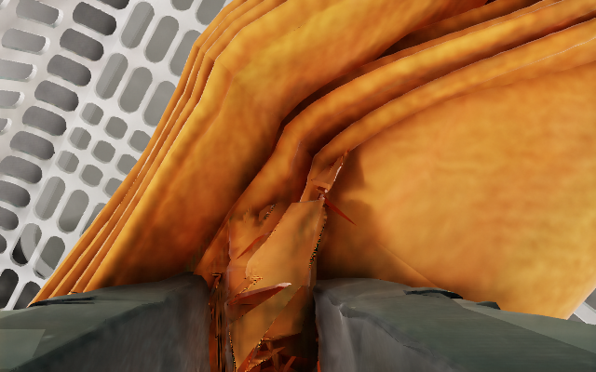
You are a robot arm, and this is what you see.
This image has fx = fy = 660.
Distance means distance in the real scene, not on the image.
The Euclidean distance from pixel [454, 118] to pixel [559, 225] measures 0.7 in.
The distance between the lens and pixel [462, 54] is 3.1 in.
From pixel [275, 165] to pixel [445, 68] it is 1.0 in.
